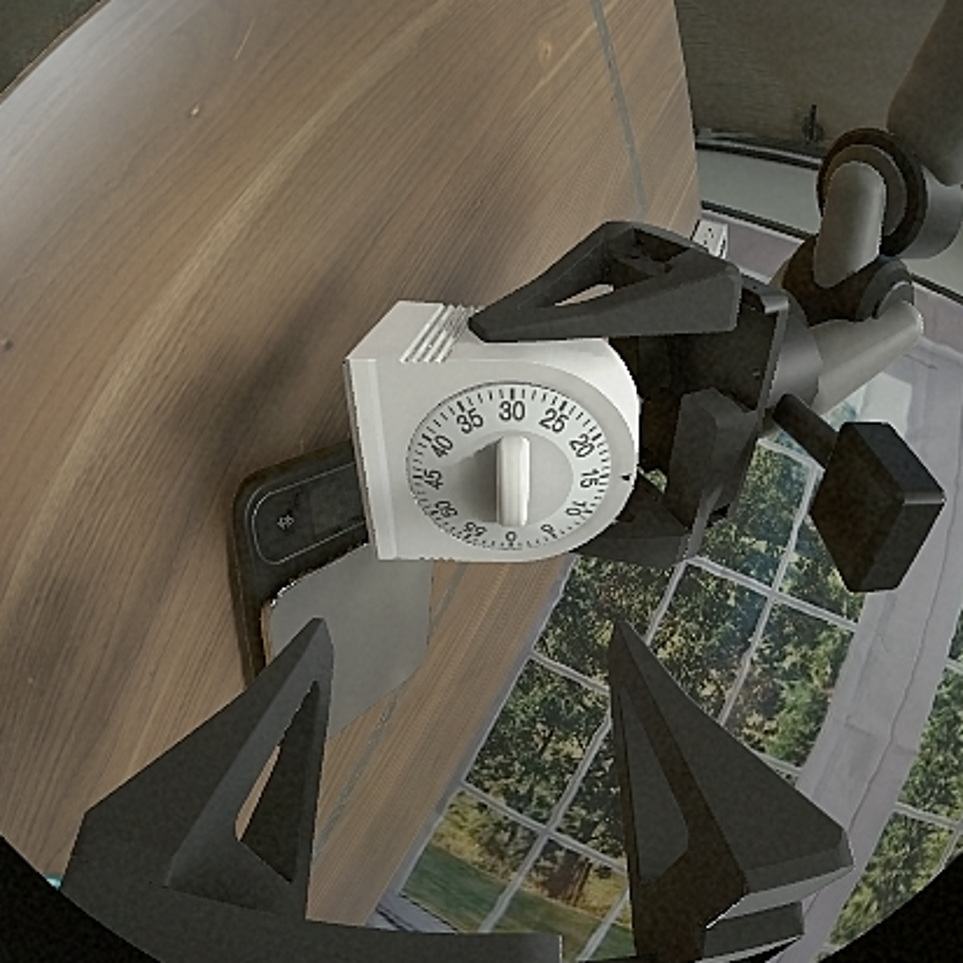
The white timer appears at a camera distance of 6.8 in.
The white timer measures 3.3 in across.
